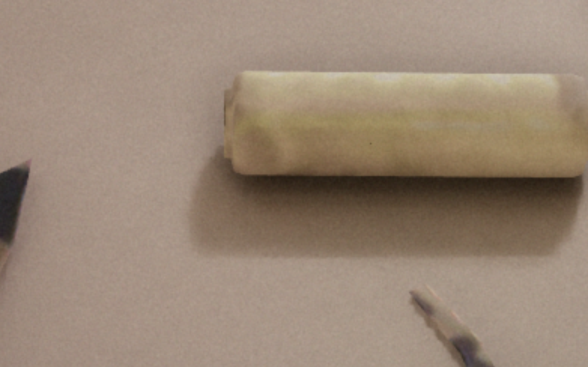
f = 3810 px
how far is the small cream cylinder @ 370,140 from the tiny fabric snippet @ 439,310 in real life
Answer in cm. Round it. Say it as you would aloud. Answer: three centimetres
What distance is there between the spot at 561,187 and the spot at 113,199 in cm? Round it. Say it as you would aloud. Answer: seven centimetres
Could you estimate how far the spot at 113,199 is from the camera in cm? Round it. Say it as you would aloud. Answer: sixty centimetres
From this vantage point, how far off is the small cream cylinder @ 370,140 in cm? Round it. Say it as you would aloud. Answer: fifty-nine centimetres
From this vantage point, how far off is the tiny fabric snippet @ 439,310 in cm? Round it. Say it as you would aloud. Answer: fifty-nine centimetres
distance the spot at 567,265 and the spot at 408,331
Answer in cm. Round it. Say it as you would aloud. Answer: three centimetres
What's the distance from my viewpoint to the spot at 408,331 in cm? Round it. Say it as you would aloud. Answer: fifty-eight centimetres
